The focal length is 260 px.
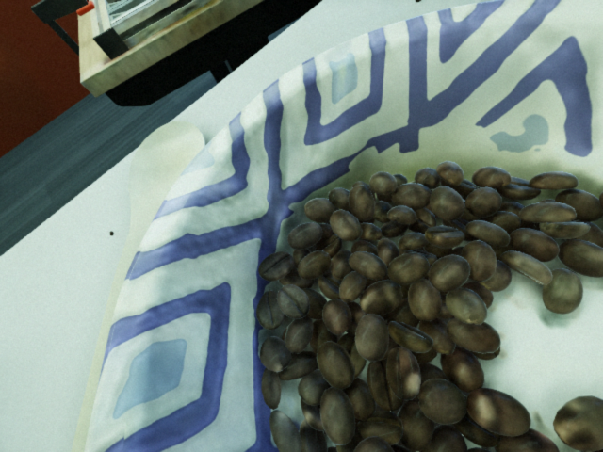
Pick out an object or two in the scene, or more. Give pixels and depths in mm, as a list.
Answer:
- coffee bean (292,300): 70 mm

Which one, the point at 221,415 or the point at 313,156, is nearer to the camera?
the point at 221,415

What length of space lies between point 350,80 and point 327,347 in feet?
0.24

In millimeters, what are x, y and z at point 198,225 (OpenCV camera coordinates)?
(-25, 0, 63)

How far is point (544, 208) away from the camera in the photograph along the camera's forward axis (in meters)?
0.07

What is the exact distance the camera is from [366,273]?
0.228ft

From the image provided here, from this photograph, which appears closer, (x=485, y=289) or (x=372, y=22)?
(x=485, y=289)

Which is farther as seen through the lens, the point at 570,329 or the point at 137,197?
the point at 137,197

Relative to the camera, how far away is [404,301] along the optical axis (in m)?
0.07

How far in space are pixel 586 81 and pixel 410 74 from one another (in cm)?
4.2

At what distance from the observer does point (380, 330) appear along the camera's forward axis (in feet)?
0.20

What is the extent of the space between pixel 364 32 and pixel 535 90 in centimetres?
10.2

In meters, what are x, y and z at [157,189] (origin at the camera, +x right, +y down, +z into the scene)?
(-0.062, -0.016, 0.113)

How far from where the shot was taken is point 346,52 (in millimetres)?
74

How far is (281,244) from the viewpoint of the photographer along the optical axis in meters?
0.08

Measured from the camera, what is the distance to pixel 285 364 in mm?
64

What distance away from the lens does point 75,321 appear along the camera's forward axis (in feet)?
0.32

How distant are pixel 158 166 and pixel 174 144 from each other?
13mm
